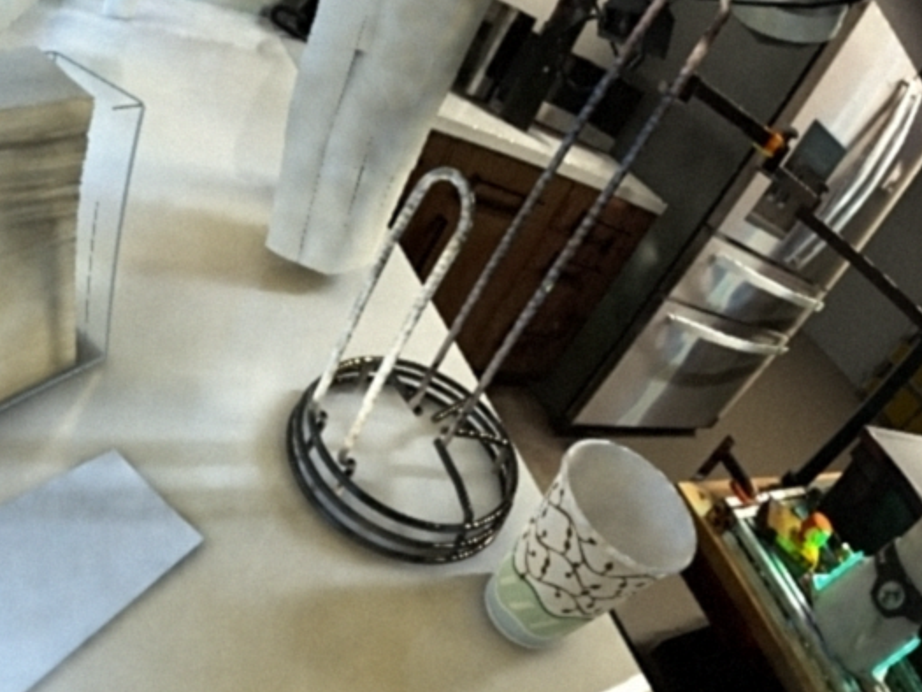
[request] The clear napkin holder located at x=122, y=113 and the patterned paper cup located at x=599, y=510: which is further from the camera? Answer in a sentence.
[reply] It's the patterned paper cup.
[request] dist the patterned paper cup located at x=599, y=510 to the paper towel roll located at x=406, y=71? Round it. Tell me briefly.
[reply] Just about 34 cm.
[request] Could you estimate how far the black wire paper towel holder located at x=297, y=413 is from the camera? Round it. Tell me briefly.
[reply] Approximately 37 cm.
